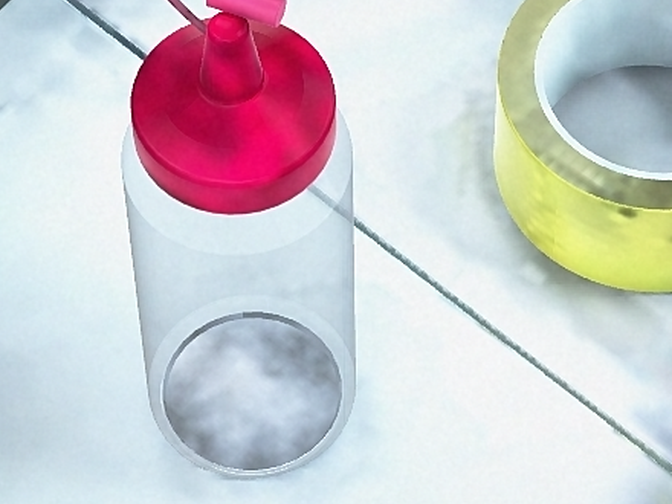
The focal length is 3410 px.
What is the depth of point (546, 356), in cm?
103.8
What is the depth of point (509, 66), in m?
1.039
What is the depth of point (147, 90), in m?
0.899
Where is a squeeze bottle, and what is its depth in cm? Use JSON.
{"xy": [242, 381], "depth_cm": 96.3}
